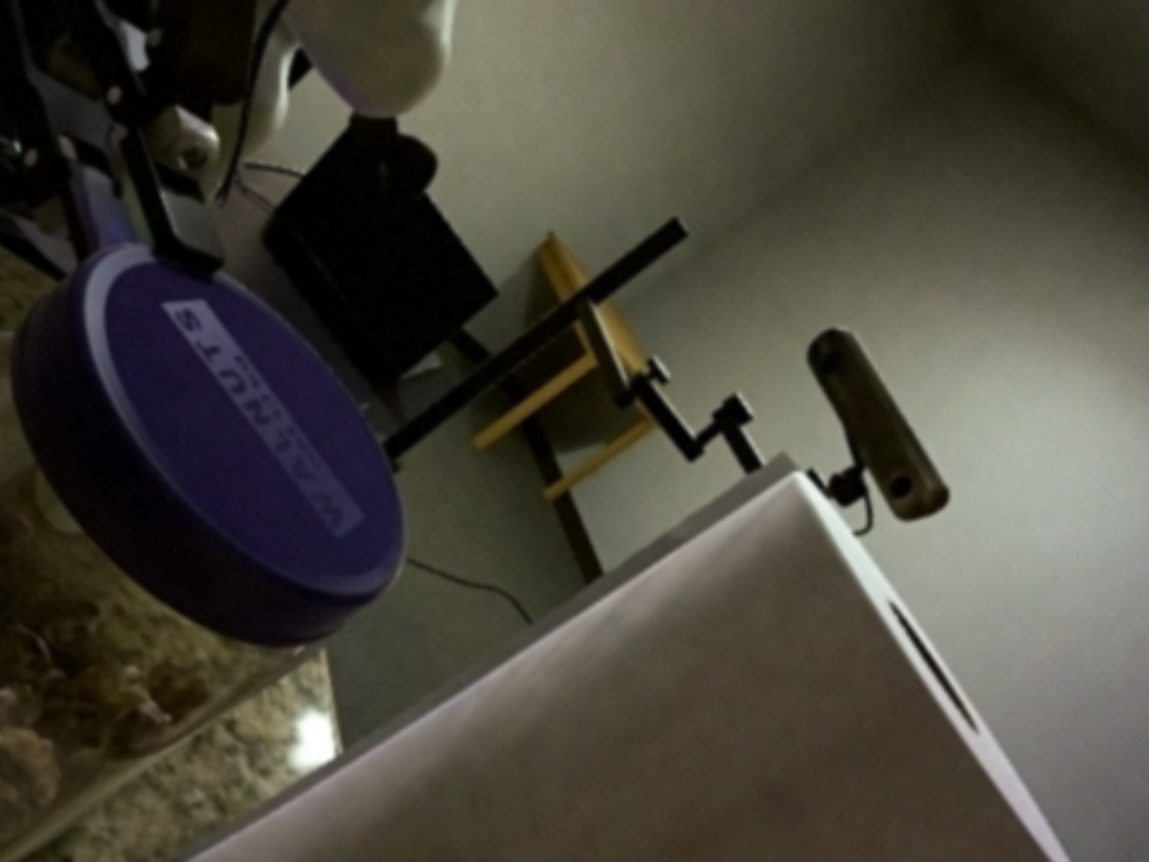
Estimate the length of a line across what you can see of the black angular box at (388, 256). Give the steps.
Actual size ≈ 33.8 cm
Edges: (317, 161), (448, 336)
Apparent size = sqrt((448 - 317)^2 + (336 - 161)^2) = 219 px
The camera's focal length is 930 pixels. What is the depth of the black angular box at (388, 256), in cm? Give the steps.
Distance from the camera = focal length * actual size / apparent size = 930 * 33.8 / 219 = 143.5 cm
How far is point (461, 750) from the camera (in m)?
0.258
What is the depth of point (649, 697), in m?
0.226
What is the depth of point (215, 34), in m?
0.255
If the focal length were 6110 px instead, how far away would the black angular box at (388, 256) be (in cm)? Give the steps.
Distance from the camera = focal length * actual size / apparent size = 6110 * 33.8 / 219 = 943.0 cm
